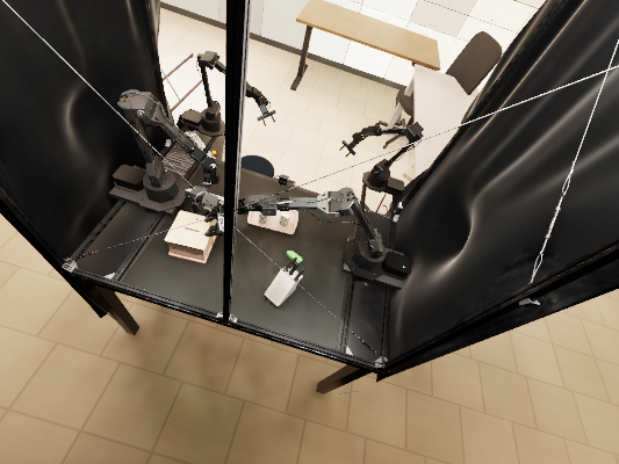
range to the wooden knife block near x=281, y=281: 108 centimeters
point x=85, y=335 depth estimate: 156 centimeters
point x=322, y=200 distance from the wooden box near x=196, y=251: 51 centimeters
3D distance between point x=437, y=326 and point x=340, y=244: 59 centimeters
dist the wooden knife block near x=281, y=281 to point x=303, y=201: 31 centimeters
distance camera to the wooden box near x=196, y=251: 110 centimeters
d(point x=426, y=209, point x=203, y=407): 147 centimeters
point x=203, y=407 rearward offset from point x=437, y=326: 63 centimeters
